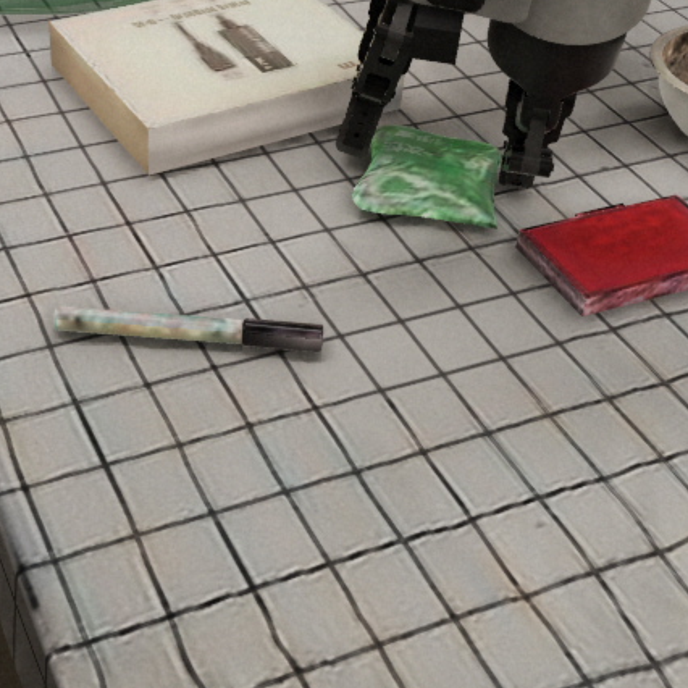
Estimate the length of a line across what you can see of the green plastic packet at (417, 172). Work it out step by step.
Physical size ≈ 8.2 cm
Edges: (368, 166), (493, 183)
Size in the image = √((493 - 368)² + (183 - 166)²) = 126 px
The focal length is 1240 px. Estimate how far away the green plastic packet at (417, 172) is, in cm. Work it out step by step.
Depth = focal length × physical size / size in the image = 1240 × 8.2 / 126 = 80.7 cm
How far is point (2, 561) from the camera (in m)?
0.59
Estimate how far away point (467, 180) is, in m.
0.80
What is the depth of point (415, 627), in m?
0.55
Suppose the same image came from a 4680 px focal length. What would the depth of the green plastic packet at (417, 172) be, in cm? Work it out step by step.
Depth = focal length × physical size / size in the image = 4680 × 8.2 / 126 = 304.6 cm
